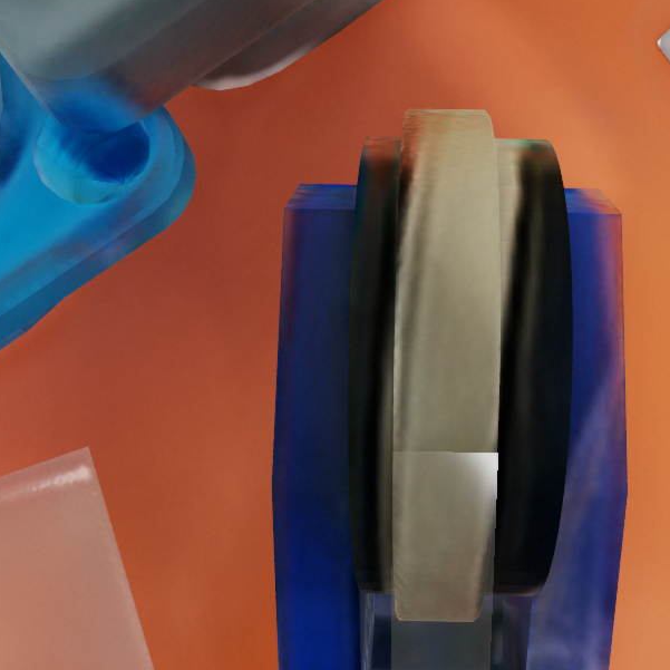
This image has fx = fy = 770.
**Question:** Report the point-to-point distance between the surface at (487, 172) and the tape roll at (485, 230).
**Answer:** 9 mm

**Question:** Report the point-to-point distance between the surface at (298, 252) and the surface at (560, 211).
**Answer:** 48 mm

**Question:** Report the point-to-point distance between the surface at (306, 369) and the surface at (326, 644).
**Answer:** 48 mm

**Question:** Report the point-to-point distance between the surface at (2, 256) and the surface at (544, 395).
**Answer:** 109 mm

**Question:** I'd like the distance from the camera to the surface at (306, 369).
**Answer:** 126 mm

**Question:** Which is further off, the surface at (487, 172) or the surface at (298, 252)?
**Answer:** the surface at (298, 252)

